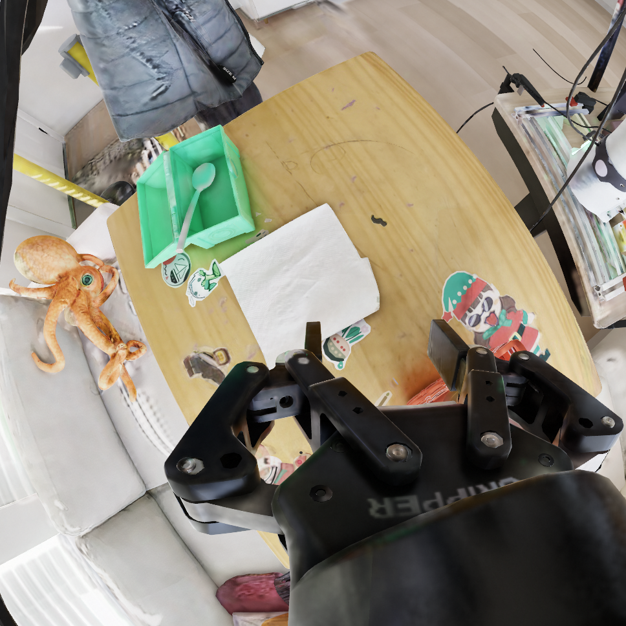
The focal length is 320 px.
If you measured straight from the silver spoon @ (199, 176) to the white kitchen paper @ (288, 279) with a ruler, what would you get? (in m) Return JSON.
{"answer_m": 0.197}
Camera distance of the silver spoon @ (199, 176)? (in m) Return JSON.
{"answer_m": 0.390}
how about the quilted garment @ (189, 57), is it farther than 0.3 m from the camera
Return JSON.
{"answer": true}
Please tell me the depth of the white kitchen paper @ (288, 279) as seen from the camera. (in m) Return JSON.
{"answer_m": 0.367}
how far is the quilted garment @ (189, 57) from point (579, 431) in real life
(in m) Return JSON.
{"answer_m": 0.725}
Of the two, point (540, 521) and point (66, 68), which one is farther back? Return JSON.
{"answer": "point (66, 68)"}
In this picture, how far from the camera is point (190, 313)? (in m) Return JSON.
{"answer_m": 0.389}
